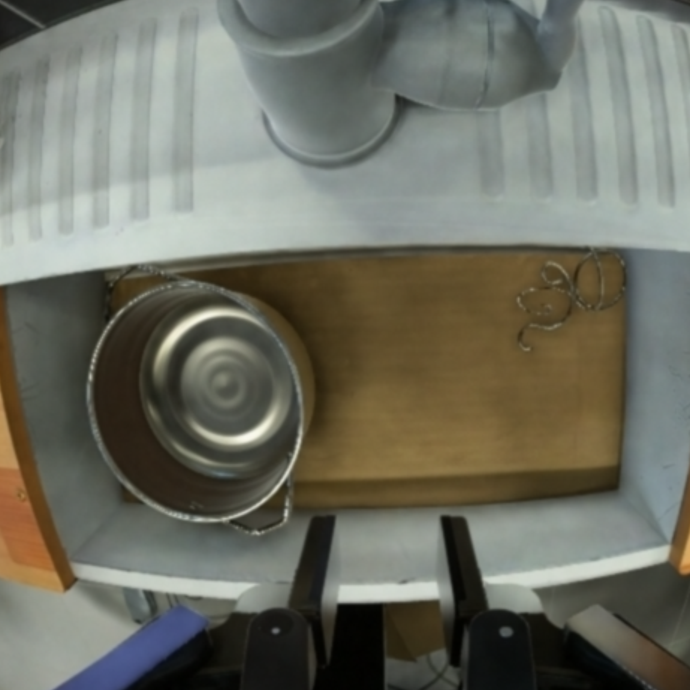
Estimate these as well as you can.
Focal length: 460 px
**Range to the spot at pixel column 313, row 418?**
approximately 266 millimetres

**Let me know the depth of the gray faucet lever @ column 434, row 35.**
approximately 83 millimetres

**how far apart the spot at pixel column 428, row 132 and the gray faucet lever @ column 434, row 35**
approximately 62 millimetres

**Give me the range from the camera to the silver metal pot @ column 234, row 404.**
approximately 271 millimetres

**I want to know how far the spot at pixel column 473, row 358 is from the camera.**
approximately 249 millimetres

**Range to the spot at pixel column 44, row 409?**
approximately 208 millimetres

